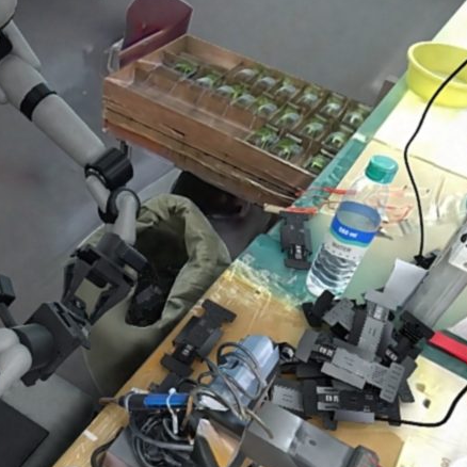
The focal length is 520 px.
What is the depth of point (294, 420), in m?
0.443
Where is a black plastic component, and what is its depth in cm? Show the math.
Pixel: (351, 401)
Endpoints: (349, 422), (353, 387)
Size in the image = sqrt((353 - 349)^2 + (422 - 387)^2) = 35 px
Actual size ≈ 4.2 cm
Depth = focal length * actual size / size in the image = 520 * 4.2 / 35 = 62.4 cm
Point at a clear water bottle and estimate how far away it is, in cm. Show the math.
Pixel: (368, 203)
Endpoints: (327, 229), (367, 247)
Size in the image = sqrt((367 - 327)^2 + (247 - 229)^2) = 44 px
Actual size ≈ 5.8 cm
Depth = focal length * actual size / size in the image = 520 * 5.8 / 44 = 68.5 cm
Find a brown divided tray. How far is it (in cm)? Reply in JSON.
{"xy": [162, 85], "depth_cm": 147.5}
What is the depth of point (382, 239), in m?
0.876
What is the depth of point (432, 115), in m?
1.168
